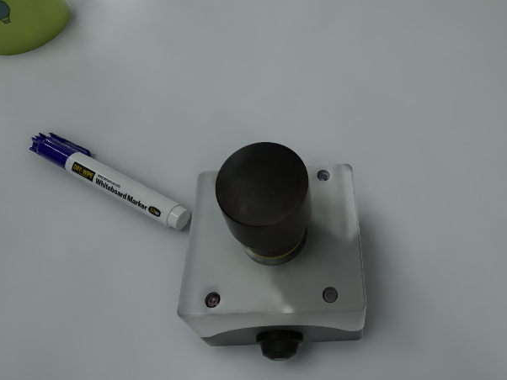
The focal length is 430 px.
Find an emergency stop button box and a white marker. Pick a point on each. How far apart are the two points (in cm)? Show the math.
Emergency stop button box: pixel (281, 296), depth: about 18.1 cm
White marker: pixel (108, 178), depth: about 27.4 cm
Gap across the image: about 12.0 cm
Depth gap = 27.4 - 18.1 = 9.3 cm
Distance = sqrt(gap across the image^2 + depth gap^2) = sqrt(12.0^2 + 9.3^2) = 15.2 cm
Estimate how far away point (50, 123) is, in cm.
32.7
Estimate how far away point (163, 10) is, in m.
0.39
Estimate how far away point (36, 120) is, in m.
0.33
